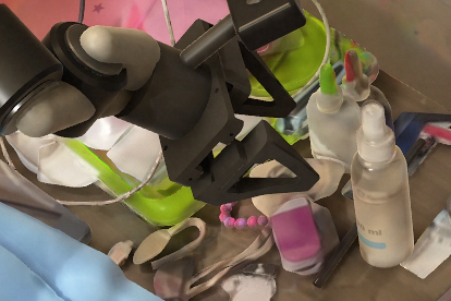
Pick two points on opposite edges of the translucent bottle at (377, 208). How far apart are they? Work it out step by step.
Actual size ≈ 4.0 cm
Opposite edges: (355, 211), (410, 204)
Size in the image = √((410 − 355)² + (211 − 204)²) = 55 px
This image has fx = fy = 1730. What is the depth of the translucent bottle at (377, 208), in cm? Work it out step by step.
Depth = focal length × actual size / size in the image = 1730 × 4.0 / 55 = 125.8 cm
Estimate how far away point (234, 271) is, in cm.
129.5
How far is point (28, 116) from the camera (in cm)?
102.1
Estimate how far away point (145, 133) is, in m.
1.355
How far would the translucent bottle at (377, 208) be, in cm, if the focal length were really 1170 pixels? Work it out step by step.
Depth = focal length × actual size / size in the image = 1170 × 4.0 / 55 = 85.1 cm
